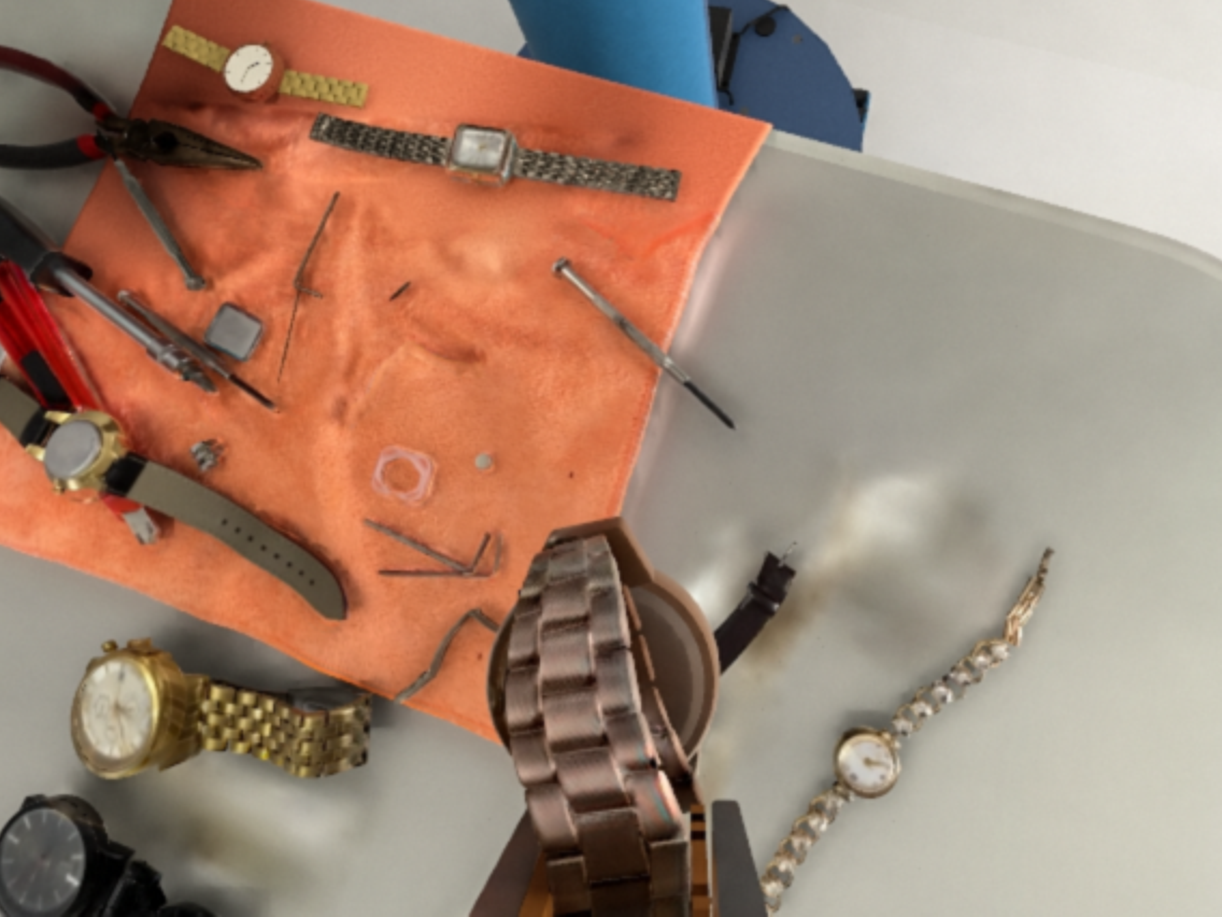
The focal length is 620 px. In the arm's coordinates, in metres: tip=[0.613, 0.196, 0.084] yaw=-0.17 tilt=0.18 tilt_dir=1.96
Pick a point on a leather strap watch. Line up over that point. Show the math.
Leather strap watch: at (78, 444)
Going straight down, the gripper lands at: (700, 659)
Error right in the image ≈ -0.245 m
Error up in the image ≈ 0.082 m
Image right, in the arm's axes = (cos(yaw), sin(yaw)) = (cos(-0.17), sin(-0.17)) = (0.986, -0.169)
Image up, in the arm's axes = (-sin(yaw), cos(yaw)) = (0.169, 0.986)
Move = error right × image right + error up × image up = -0.245 × (0.986, -0.169) + 0.082 × (0.169, 0.986) = (-0.228, 0.122) m
Goal = tip + move = (0.613, 0.196) + (-0.228, 0.122) = (0.385, 0.318) m
Length of the move = √((-0.228)² + 0.122²) = 0.259 m
Lined up before the move (within 0.02 m)? 0.259 ≥ 0.02, so no
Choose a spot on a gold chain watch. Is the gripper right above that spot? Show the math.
Gold chain watch: at (857, 771)
Going straight down, the gripper lands at: (700, 659)
Error right in the image ≈ 0.056 m
Error up in the image ≈ -0.036 m
Image right, in the arm's axes = (cos(yaw), sin(yaw)) = (cos(-0.17), sin(-0.17)) = (0.986, -0.169)
Image up, in the arm's axes = (-sin(yaw), cos(yaw)) = (0.169, 0.986)
Move = error right × image right + error up × image up = 0.056 × (0.986, -0.169) + (-0.036) × (0.169, 0.986) = (0.049, -0.045) m
Goal = tip + move = (0.613, 0.196) + (0.049, -0.045) = (0.662, 0.151) m
Length of the move = √(0.049² + (-0.045)²) = 0.067 m
Lined up (within 0.02 m)? 0.067 ≥ 0.02, so no
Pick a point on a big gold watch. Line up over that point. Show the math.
Big gold watch: at (313, 741)
Going straight down, the gripper lands at: (700, 659)
Error right in the image ≈ -0.139 m
Error up in the image ≈ -0.028 m
Image right, in the arm's axes = (cos(yaw), sin(yaw)) = (cos(-0.17), sin(-0.17)) = (0.986, -0.169)
Image up, in the arm's axes = (-sin(yaw), cos(yaw)) = (0.169, 0.986)
Move = error right × image right + error up × image up = -0.139 × (0.986, -0.169) + (-0.028) × (0.169, 0.986) = (-0.142, -0.004) m
Goal = tip + move = (0.613, 0.196) + (-0.142, -0.004) = (0.471, 0.192) m
Length of the move = √((-0.142)² + (-0.004)²) = 0.142 m
Lined up before the move (within 0.02 m)? 0.142 ≥ 0.02, so no
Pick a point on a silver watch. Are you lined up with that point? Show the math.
Silver watch: at (474, 162)
Going straight down, the gripper lands at: (700, 659)
Error right in the image ≈ -0.094 m
Error up in the image ≈ 0.201 m
Image right, in the arm's axes = (cos(yaw), sin(yaw)) = (cos(-0.17), sin(-0.17)) = (0.986, -0.169)
Image up, in the arm's axes = (-sin(yaw), cos(yaw)) = (0.169, 0.986)
Move = error right × image right + error up × image up = -0.094 × (0.986, -0.169) + 0.201 × (0.169, 0.986) = (-0.059, 0.214) m
Goal = tip + move = (0.613, 0.196) + (-0.059, 0.214) = (0.554, 0.410) m
Length of the move = √((-0.059)² + 0.214²) = 0.222 m
Lined up (within 0.02 m)? 0.222 ≥ 0.02, so no
